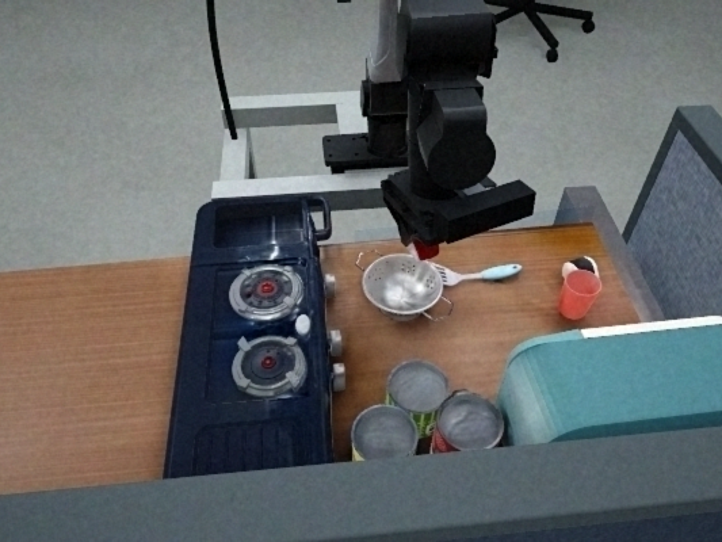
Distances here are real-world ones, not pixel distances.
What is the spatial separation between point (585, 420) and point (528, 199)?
195 millimetres

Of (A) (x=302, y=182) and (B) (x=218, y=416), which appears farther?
(A) (x=302, y=182)

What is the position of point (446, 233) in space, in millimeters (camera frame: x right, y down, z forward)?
(74, -32, 527)

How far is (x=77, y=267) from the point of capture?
2.622 feet

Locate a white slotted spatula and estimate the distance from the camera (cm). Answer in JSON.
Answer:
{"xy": [451, 281], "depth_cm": 77.8}

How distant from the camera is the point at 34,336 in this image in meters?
0.722

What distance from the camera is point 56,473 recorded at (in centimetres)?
60.6

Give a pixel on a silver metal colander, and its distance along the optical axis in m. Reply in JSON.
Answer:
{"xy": [398, 289], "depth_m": 0.764}

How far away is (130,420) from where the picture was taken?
2.120 ft

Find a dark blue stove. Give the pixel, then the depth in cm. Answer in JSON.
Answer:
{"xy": [256, 354], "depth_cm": 64.9}

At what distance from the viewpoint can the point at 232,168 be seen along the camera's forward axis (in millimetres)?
1005

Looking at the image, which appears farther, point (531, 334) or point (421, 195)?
point (531, 334)

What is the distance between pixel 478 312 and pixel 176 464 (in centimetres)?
38.8

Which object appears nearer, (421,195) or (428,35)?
(428,35)

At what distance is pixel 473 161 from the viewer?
49.6cm

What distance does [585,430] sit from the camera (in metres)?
0.476

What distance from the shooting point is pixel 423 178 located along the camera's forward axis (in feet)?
1.916

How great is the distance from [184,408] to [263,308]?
0.473ft

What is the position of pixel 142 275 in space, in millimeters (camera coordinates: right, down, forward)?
(-283, 6, 789)

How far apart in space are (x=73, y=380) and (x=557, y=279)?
597mm
